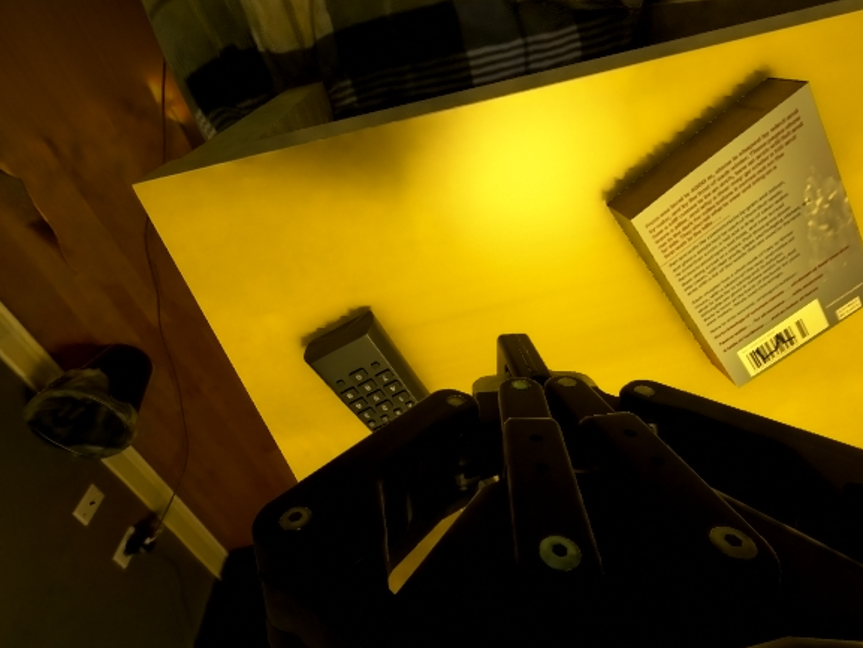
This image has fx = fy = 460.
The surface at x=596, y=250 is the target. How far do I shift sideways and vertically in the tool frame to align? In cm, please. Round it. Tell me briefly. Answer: Go 8 centimetres to the right and 1 centimetre up.
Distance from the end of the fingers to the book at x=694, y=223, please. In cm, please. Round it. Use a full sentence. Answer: From the end effector fingertips to the book at x=694, y=223 it is 16 centimetres.
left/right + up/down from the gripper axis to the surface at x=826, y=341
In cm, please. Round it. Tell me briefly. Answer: Move 28 centimetres to the right and 7 centimetres down.
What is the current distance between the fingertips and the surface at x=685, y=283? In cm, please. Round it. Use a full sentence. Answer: Measured from the fingertips, the surface at x=685, y=283 is 17 centimetres away.
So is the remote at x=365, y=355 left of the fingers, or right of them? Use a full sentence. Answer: To grasp the remote at x=365, y=355, the jaws have to slide left.
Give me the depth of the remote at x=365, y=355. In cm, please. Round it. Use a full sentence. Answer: From the viewpoint of this photo, the remote at x=365, y=355 is 28 centimetres away.
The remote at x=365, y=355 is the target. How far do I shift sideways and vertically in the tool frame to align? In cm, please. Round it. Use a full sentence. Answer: It's 7 centimetres to the left and 5 centimetres down in the gripper's frame.
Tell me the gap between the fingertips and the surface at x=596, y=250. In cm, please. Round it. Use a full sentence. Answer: The gap between the jaw tips and the surface at x=596, y=250 is about 15 centimetres.
